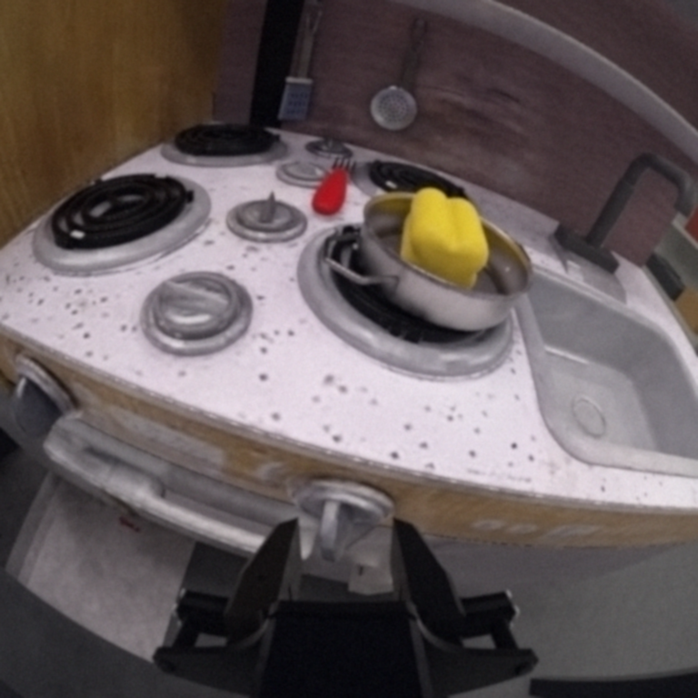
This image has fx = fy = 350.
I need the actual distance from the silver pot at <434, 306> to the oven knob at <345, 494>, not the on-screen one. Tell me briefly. roughly 3.7 in
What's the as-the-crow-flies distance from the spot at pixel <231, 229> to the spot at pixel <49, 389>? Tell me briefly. approx 5.7 in
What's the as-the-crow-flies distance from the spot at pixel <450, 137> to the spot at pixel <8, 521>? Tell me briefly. Estimated: 37.4 in.
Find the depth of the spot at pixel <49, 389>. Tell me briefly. Around 5.6 in.
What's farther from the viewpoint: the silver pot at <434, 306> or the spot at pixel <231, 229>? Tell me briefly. The spot at pixel <231, 229> is more distant.
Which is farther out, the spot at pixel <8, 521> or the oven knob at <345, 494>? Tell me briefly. the spot at pixel <8, 521>
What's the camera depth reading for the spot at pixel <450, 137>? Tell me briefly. The spot at pixel <450, 137> sits about 14.0 in away.
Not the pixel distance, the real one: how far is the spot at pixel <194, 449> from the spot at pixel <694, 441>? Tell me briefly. Roughly 15.7 in.
